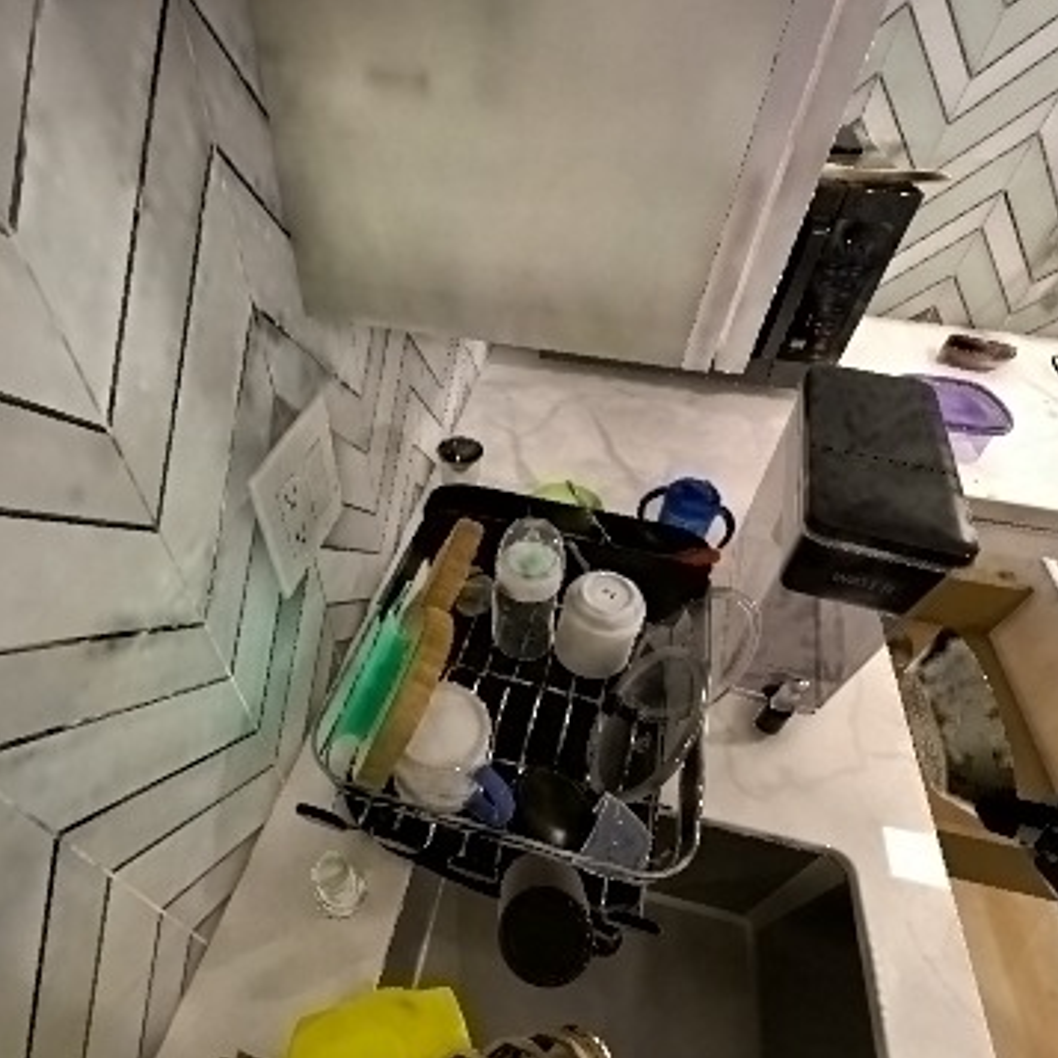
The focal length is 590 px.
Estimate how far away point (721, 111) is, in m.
0.314
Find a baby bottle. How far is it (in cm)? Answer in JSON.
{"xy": [531, 617], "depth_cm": 57.5}
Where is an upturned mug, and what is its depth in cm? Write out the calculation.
Position in the image: (585, 641)
Edge pixels: (581, 675), (615, 572)
Span in pixels = sqrt((615 - 581)**2 + (675 - 572)**2) = 108 px
Physical span ~ 11.0 cm
Depth = focal length * physical span / span in pixels = 590 * 11.0 / 108 = 60.1 cm
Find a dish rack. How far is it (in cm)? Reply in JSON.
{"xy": [377, 813], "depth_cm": 57.6}
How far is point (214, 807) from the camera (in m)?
0.473
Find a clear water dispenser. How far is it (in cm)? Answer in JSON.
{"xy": [854, 611], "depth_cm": 54.1}
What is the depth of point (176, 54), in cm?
28.8
